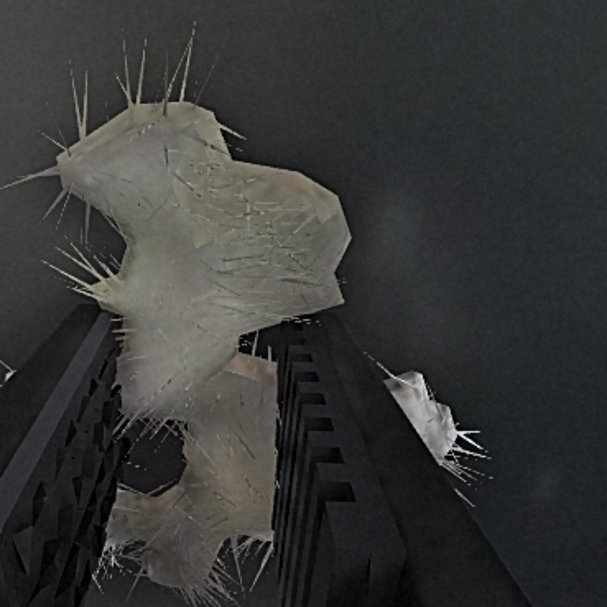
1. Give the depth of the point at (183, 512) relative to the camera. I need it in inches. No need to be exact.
The point at (183, 512) has a depth from the camera of 3 in.
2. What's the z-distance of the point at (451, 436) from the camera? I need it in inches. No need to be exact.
The depth at the point at (451, 436) is 3 in.
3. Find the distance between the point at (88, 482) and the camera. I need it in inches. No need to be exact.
The depth of the point at (88, 482) is 2 in.
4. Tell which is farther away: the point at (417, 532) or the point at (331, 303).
Measured from the camera, the farther of the point at (417, 532) and the point at (331, 303) is the point at (331, 303).
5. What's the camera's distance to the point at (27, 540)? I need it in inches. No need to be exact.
In this image, the depth of the point at (27, 540) is roughly 1 in.
